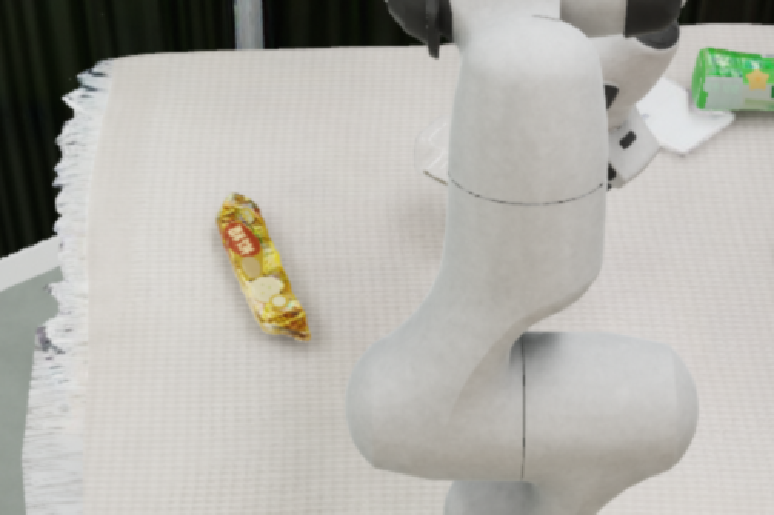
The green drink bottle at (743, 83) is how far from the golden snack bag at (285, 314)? About 59 centimeters
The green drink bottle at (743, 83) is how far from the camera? About 212 centimeters
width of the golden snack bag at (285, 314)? About 5 centimeters
